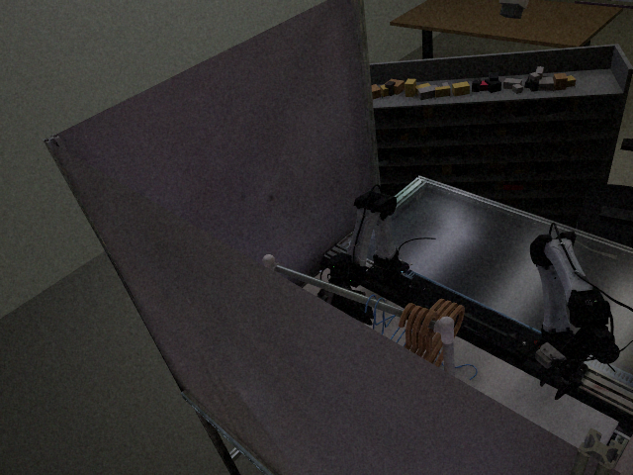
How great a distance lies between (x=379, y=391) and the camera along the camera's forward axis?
0.727 metres

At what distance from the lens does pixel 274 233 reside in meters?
1.892

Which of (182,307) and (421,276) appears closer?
(182,307)

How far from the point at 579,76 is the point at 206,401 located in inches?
94.41

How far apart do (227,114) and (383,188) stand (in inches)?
70.90

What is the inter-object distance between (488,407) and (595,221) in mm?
2271

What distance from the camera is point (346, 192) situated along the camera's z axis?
2.128 m

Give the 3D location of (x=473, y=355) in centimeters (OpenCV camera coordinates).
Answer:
(49.9, 37.6, 169.3)

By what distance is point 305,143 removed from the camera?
184.6 cm

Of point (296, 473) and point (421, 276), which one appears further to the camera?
point (421, 276)

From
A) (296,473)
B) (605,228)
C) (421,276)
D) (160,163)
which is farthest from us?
(605,228)

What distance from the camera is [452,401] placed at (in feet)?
1.990

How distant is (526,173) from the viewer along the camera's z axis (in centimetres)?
295.9

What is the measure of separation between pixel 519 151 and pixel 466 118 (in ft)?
1.191

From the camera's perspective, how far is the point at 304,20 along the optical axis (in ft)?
5.393

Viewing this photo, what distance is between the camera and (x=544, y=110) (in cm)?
272.5

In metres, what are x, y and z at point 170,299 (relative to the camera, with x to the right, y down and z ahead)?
(-0.338, 0.143, 1.233)

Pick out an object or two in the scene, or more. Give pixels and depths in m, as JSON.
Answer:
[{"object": "clothes rack", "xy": [335, 289], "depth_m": 1.244}]
